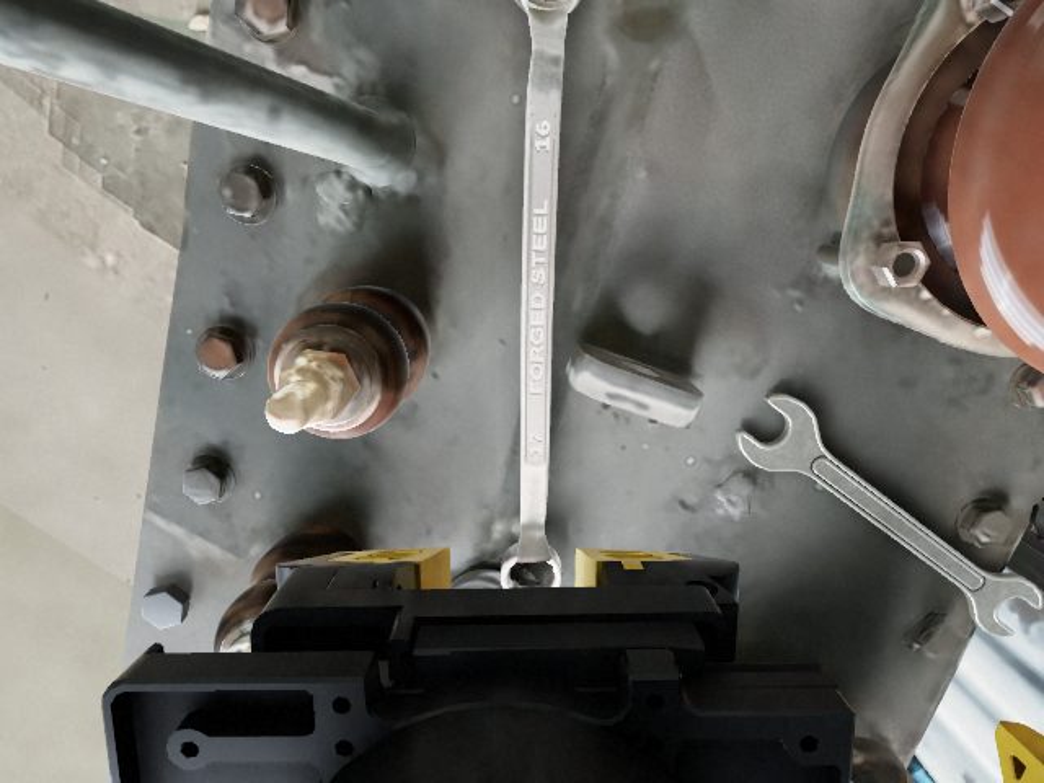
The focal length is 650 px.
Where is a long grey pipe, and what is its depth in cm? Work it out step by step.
Position in the image: (180, 79)
Edge pixels: (193, 120), (217, 49)
Size in pixels = sqrt((217 - 193)**2 + (120 - 49)**2) = 75 px
Actual size ~ 2.2 cm
Depth = focal length * actual size / size in pixels = 650 * 2.2 / 75 = 19.1 cm
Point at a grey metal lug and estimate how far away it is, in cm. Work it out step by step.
Position in the image: (674, 408)
Edge pixels: (567, 363), (697, 409)
Size in pixels = sqrt((697 - 567)**2 + (409 - 363)**2) = 138 px
Actual size ~ 5.6 cm
Depth = focal length * actual size / size in pixels = 650 * 5.6 / 138 = 26.4 cm
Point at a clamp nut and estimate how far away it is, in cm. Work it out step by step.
Position in the image: (884, 261)
Edge pixels: (900, 241), (900, 286)
Size in pixels = 286 - 241 = 45 px
Actual size ~ 1.5 cm
Depth = focal length * actual size / size in pixels = 650 * 1.5 / 45 = 21.7 cm
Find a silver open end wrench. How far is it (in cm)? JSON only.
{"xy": [801, 444], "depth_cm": 29.0}
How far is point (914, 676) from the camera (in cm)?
32.9
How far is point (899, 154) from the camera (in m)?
0.223
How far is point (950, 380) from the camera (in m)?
0.290
